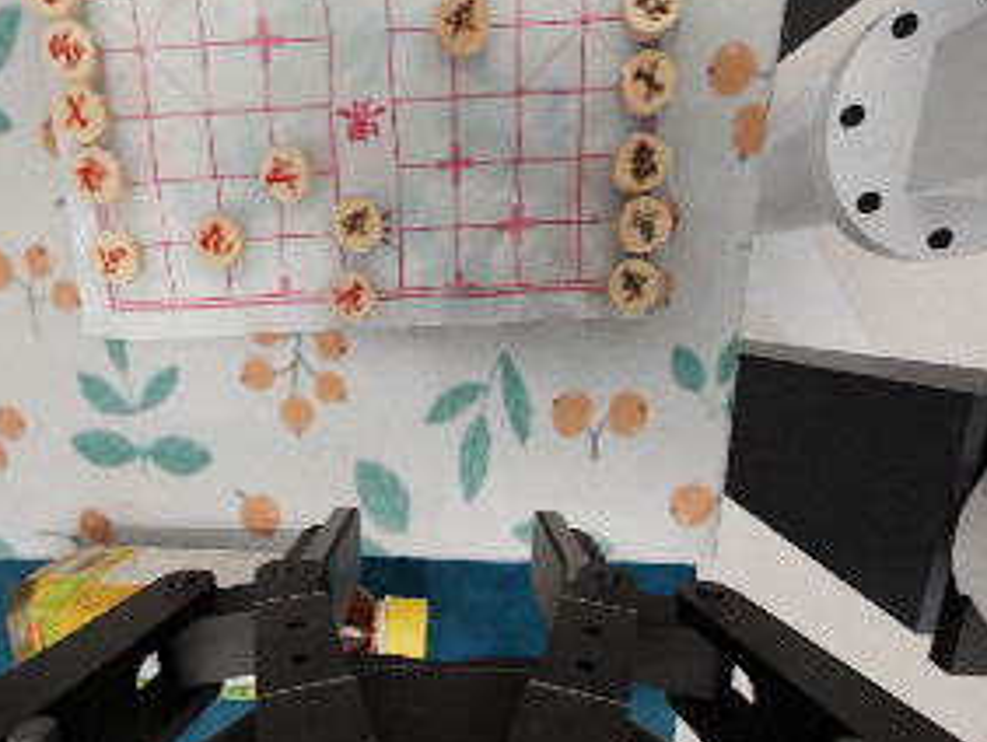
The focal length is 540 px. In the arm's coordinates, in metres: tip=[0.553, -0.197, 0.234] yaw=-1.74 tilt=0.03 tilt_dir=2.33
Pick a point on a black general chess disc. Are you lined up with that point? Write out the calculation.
Black general chess disc: pixel (656, 5)
Going straight down, the gripper lands at: (454, 431)
Gap right in the image ≈ 0.086 m
Gap up in the image ≈ 0.194 m
Image right, in the arm's axes = (cos(yaw), sin(yaw)) = (cos(-1.74), sin(-1.74)) = (-0.168, -0.986)
Image up, in the arm's axes = (-sin(yaw), cos(yaw)) = (0.986, -0.168)
Move = gap right × image right + gap up × image up = 0.086 × (-0.168, -0.986) + 0.194 × (0.986, -0.168) = (0.177, -0.117) m
Goal = tip + move = (0.553, -0.197) + (0.177, -0.117) = (0.730, -0.314) m
Distance to move = √(0.177² + (-0.117)²) = 0.212 m
Lined up (within 0.02 m)? 0.212 ≥ 0.02, so no
